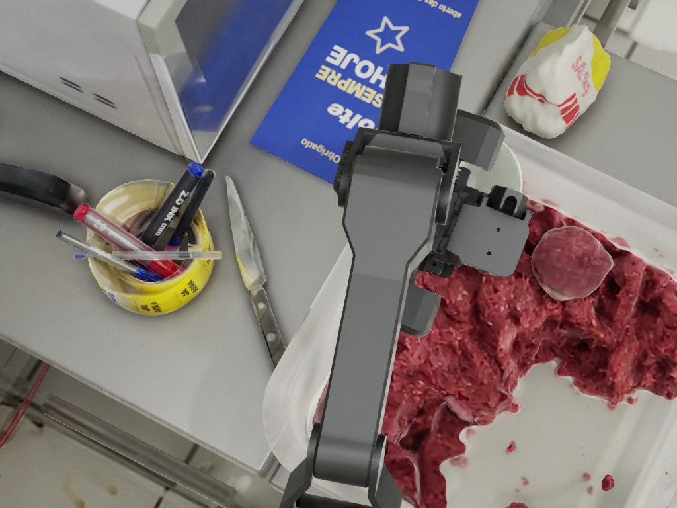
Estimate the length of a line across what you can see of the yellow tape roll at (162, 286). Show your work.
Physical size ≈ 10.3 cm
Endpoints: (99, 285), (203, 287)
Apparent size = √((203 − 99)² + (287 − 285)²) = 104 px
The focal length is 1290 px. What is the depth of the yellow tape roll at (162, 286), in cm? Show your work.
Depth = focal length × physical size / apparent size = 1290 × 10.3 / 104 = 127.8 cm
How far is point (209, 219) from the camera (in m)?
1.336
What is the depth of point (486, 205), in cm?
102.2
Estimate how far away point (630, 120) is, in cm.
138.4
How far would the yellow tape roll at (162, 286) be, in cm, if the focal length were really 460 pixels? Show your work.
Depth = focal length × physical size / apparent size = 460 × 10.3 / 104 = 45.6 cm
